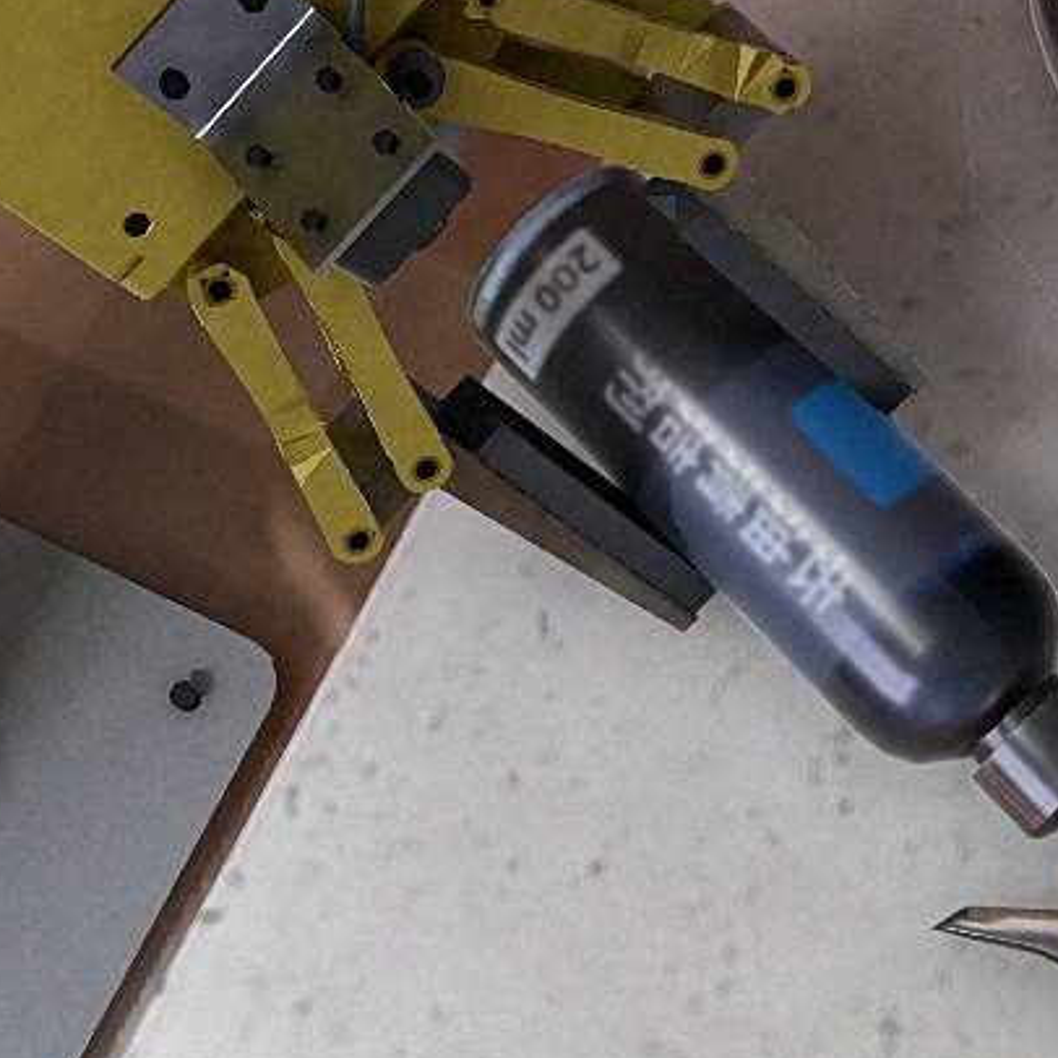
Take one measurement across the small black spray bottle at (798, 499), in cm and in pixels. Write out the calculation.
Actual size ≈ 14.0 cm
Edge pixels: (520, 221), (1021, 722)
Size in pixels = sqrt((1021 - 520)^2 + (722 - 221)^2) = 709 px
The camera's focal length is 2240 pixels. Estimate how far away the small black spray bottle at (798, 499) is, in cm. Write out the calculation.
Depth = focal length * actual size / size in pixels = 2240 * 14.0 / 709 = 44.2 cm
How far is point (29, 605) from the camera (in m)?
1.276
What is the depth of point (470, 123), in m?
0.374
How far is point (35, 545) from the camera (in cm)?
128.7
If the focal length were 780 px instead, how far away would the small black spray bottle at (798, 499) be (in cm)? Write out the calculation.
Depth = focal length * actual size / size in pixels = 780 * 14.0 / 709 = 15.4 cm
